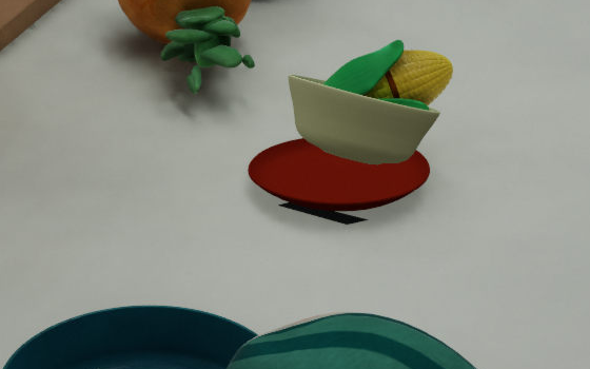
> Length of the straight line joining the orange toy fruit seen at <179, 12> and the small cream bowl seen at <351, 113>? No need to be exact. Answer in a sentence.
The actual distance between the orange toy fruit seen at <179, 12> and the small cream bowl seen at <351, 113> is close to 20 cm.
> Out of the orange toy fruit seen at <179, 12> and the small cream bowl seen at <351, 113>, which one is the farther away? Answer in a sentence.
From the camera's viewpoint, the farther of the orange toy fruit seen at <179, 12> and the small cream bowl seen at <351, 113> is the orange toy fruit.
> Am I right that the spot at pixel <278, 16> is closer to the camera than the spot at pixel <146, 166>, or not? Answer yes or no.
no
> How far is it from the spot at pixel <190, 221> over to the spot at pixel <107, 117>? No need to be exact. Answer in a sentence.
The estimated distance from the spot at pixel <107, 117> to the spot at pixel <190, 221> is 14 cm.
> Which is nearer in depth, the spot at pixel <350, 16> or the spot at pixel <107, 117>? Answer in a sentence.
Between the spot at pixel <107, 117> and the spot at pixel <350, 16>, the nearer to the camera turns out to be the spot at pixel <107, 117>.
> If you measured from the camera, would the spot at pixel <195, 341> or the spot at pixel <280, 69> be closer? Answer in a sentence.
Measured from the camera, the closer of the spot at pixel <195, 341> and the spot at pixel <280, 69> is the spot at pixel <195, 341>.
